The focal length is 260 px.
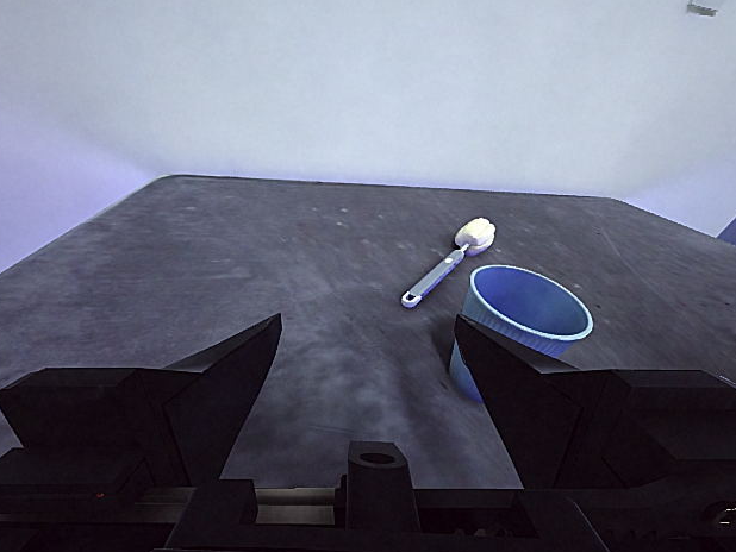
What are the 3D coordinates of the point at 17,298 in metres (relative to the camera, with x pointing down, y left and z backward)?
(0.023, 0.375, -0.274)

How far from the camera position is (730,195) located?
1012mm

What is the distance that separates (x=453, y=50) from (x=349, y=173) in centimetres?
35.7

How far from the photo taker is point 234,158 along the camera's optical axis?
649 mm

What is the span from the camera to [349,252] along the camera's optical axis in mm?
427

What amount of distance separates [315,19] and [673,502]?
755mm

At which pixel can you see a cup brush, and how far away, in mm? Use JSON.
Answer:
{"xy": [482, 230], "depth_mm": 454}

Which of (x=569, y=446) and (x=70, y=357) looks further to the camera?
(x=70, y=357)

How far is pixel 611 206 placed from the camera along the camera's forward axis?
2.717 feet

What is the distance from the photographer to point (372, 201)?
0.630 meters

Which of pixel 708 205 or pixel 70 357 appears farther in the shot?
pixel 708 205

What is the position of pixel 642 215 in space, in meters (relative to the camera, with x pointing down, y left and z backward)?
(-0.176, -0.795, -0.781)

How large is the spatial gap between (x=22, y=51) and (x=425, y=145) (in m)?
0.844

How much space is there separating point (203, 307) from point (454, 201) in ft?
2.040

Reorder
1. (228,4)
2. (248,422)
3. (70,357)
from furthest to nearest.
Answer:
(228,4) → (70,357) → (248,422)

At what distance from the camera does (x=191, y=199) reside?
0.526 metres

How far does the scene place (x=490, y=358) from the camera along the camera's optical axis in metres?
0.104

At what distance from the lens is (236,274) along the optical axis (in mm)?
349
